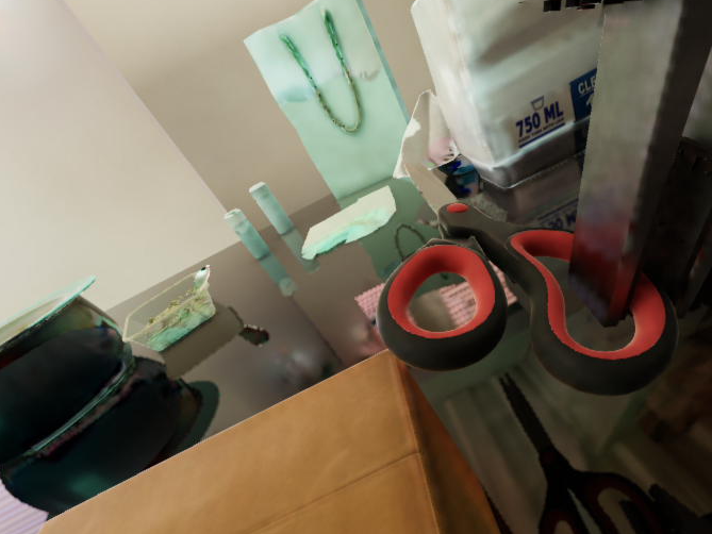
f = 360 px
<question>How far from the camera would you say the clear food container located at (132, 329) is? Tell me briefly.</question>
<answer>55.7cm from the camera.</answer>
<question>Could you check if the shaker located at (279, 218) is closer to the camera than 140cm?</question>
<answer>Yes</answer>
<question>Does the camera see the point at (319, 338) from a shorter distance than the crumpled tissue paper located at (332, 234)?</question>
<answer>Yes</answer>
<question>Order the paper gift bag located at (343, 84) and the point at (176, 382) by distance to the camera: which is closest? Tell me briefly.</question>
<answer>Pretty sure it's the point at (176, 382).</answer>
